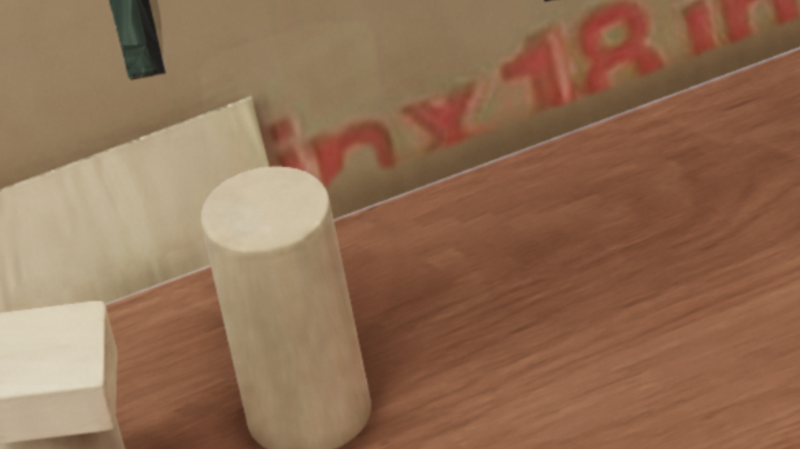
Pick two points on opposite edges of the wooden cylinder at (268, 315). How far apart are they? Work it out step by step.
Real size ~ 3.1 cm
Opposite edges: (224, 325), (349, 298)
Size in pixels = sqrt((349 - 224)**2 + (325 - 298)**2) = 128 px
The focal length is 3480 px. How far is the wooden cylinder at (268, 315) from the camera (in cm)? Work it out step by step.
Distance from the camera = focal length * real size / size in pixels = 3480 * 3.1 / 128 = 84.3 cm
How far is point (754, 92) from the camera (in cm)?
93.2
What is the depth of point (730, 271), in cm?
88.2
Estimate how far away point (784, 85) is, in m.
0.931
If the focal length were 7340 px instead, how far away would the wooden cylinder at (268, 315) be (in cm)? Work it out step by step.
Distance from the camera = focal length * real size / size in pixels = 7340 * 3.1 / 128 = 177.8 cm
